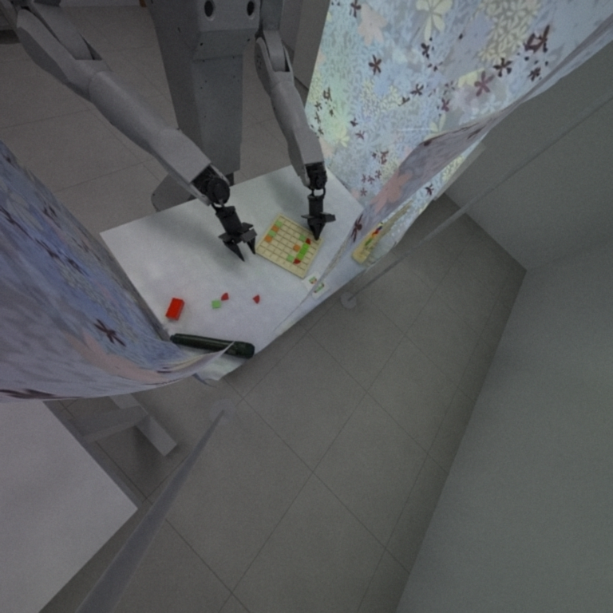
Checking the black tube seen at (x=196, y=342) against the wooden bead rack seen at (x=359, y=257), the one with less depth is the black tube.
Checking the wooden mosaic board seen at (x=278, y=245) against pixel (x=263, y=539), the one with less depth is the wooden mosaic board seen at (x=278, y=245).
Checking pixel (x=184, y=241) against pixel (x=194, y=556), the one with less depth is pixel (x=184, y=241).
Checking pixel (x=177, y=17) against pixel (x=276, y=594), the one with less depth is pixel (x=177, y=17).
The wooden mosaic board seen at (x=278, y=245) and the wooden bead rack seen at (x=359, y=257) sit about 349 mm from each other.
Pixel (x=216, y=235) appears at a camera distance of 799 mm.
